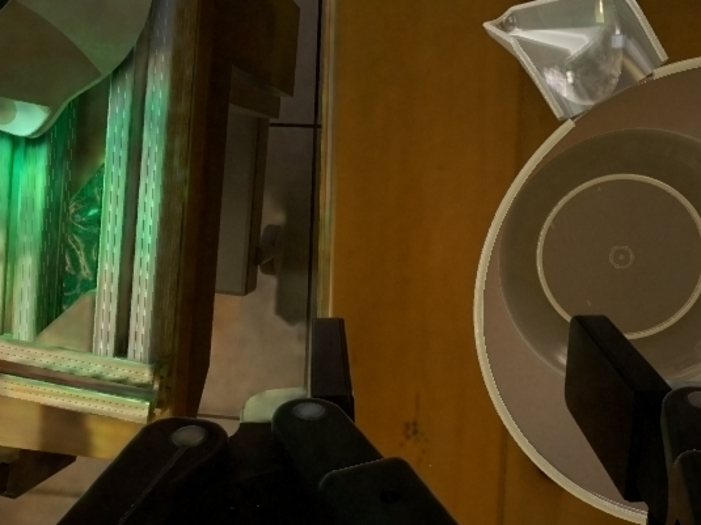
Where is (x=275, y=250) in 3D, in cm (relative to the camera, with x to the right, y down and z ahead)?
(-11.3, -1.8, 120.6)

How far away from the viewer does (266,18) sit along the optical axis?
65.3 centimetres

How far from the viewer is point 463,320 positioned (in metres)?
0.352

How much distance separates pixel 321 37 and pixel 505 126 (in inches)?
36.99

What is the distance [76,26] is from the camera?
1.323ft

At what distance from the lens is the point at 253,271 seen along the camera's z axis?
44.88 inches

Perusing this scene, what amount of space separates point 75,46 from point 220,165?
0.173 metres

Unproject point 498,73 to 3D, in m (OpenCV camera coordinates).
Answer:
(0.063, -0.081, 0.340)

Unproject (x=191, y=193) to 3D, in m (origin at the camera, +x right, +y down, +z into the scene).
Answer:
(-0.101, -0.044, 0.506)

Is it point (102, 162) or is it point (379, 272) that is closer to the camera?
point (379, 272)

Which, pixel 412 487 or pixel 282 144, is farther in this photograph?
pixel 282 144

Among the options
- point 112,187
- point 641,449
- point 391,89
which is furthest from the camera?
point 112,187

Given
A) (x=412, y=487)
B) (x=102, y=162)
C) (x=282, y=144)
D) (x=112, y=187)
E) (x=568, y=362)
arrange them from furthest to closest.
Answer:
1. (x=282, y=144)
2. (x=102, y=162)
3. (x=112, y=187)
4. (x=568, y=362)
5. (x=412, y=487)

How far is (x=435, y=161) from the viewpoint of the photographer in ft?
1.138

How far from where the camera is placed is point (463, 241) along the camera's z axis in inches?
13.74

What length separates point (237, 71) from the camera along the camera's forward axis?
611 mm

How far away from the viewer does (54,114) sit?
0.452 meters

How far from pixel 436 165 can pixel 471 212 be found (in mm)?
25

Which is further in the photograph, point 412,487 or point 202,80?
point 202,80

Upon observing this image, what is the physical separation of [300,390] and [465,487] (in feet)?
0.791

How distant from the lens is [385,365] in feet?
1.178

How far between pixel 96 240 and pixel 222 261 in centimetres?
60.3

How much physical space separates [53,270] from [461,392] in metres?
0.283
